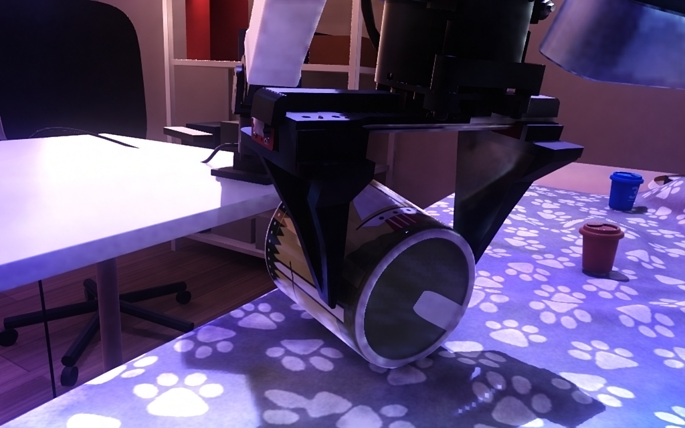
### Measure how far the small blue container seen at (621, 187) and the small brown toy cup seen at (596, 249) are from each other.
274 millimetres.

### What is the depth value of the small blue container seen at (621, 187)?
629 millimetres.

### How much further from the lens than pixel (291, 368) is the small brown toy cup seen at (596, 249)?
151 millimetres.

